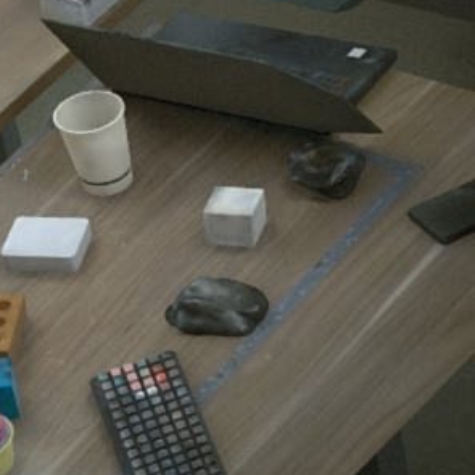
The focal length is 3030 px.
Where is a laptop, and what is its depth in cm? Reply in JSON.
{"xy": [234, 76], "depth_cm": 364.1}
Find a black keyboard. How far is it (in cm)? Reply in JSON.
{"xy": [153, 459], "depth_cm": 328.2}
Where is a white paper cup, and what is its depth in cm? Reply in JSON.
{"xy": [100, 136], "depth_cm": 365.5}
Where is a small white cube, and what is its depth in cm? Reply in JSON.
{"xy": [240, 227], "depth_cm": 356.4}
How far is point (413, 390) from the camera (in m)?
3.319
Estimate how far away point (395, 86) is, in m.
3.778
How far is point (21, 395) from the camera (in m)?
3.450
